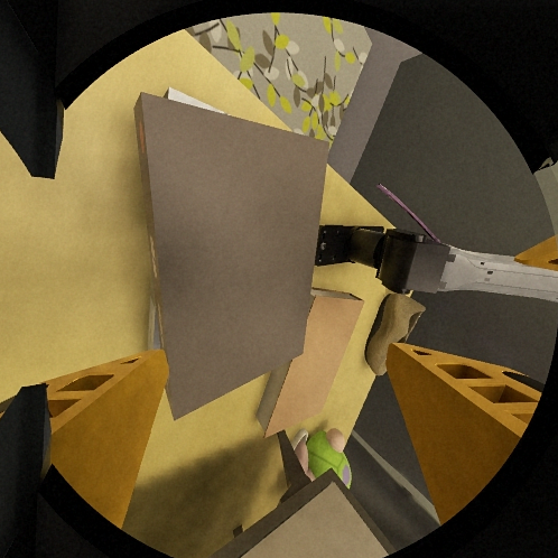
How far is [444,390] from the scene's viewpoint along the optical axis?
0.217 feet

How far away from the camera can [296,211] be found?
0.22 m

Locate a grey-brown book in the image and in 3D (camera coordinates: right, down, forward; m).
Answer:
(224, 309), at (-0.052, 0.024, 0.208)

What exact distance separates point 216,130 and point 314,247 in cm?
15.2

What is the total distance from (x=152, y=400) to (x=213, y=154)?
15.2 cm

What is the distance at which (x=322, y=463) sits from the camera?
54.8 centimetres

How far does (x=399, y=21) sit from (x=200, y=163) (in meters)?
0.17

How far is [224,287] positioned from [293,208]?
10.1 cm

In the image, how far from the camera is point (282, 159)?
0.608 ft

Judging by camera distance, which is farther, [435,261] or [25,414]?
[435,261]

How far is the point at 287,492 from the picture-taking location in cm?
39.0

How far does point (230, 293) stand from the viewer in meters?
0.20

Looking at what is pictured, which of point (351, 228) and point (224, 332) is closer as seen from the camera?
point (224, 332)

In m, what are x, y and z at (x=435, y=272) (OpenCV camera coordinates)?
(0.208, -0.015, 0.294)

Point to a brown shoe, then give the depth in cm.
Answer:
[390, 327], 57.4 cm

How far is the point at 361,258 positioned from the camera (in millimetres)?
373

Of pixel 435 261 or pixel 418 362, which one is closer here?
pixel 418 362

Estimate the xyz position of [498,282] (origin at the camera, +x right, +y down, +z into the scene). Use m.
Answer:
(0.287, -0.001, 0.292)

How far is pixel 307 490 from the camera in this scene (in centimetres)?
37.4
